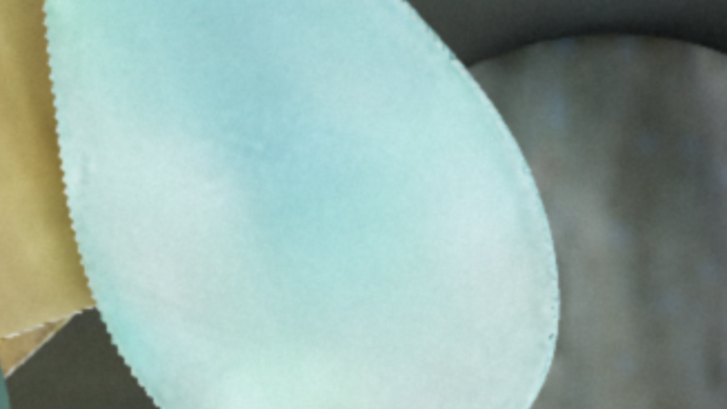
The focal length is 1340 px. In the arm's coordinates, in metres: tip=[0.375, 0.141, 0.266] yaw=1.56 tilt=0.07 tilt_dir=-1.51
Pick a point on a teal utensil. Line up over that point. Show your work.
Teal utensil: pixel (325, 332)
Going straight down, the gripper lands: above the image
Offset right in the image: about -0.020 m
Offset up in the image: about -0.042 m
Image right, in the arm's axes = (cos(yaw), sin(yaw)) = (cos(1.56), sin(1.56)) = (0.011, 1.000)
Image up, in the arm's axes = (-sin(yaw), cos(yaw)) = (-1.000, 0.011)
Move = offset right * image right + offset up * image up = -0.020 * (0.011, 1.000) + (-0.042) * (-1.000, 0.011) = (0.042, -0.020) m
Goal = tip + move = (0.375, 0.141) + (0.042, -0.020) = (0.417, 0.121) m
Length of the move = sqrt(0.042^2 + (-0.020)^2) = 0.047 m
Lined up before moving (within 0.02 m)? 0.047 >= 0.02, so no
